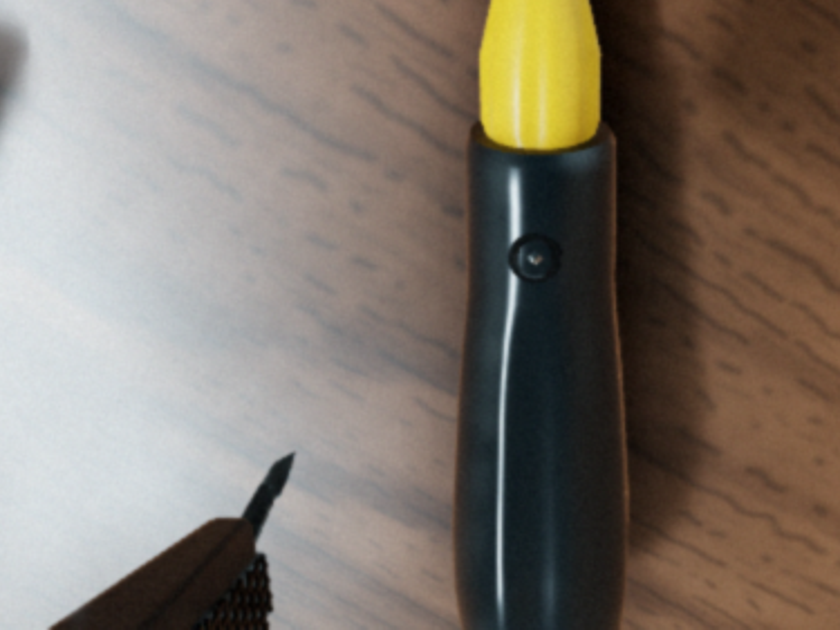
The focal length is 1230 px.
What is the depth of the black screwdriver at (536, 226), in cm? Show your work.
Actual size ≈ 1.7 cm
Edges: (466, 226), (615, 226)
Apparent size = 615 - 466 = 149 px
Distance = focal length · actual size / apparent size = 1230 · 1.7 / 149 = 14.0 cm
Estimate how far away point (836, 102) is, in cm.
14.3
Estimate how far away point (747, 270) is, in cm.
15.4
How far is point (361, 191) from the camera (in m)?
0.15
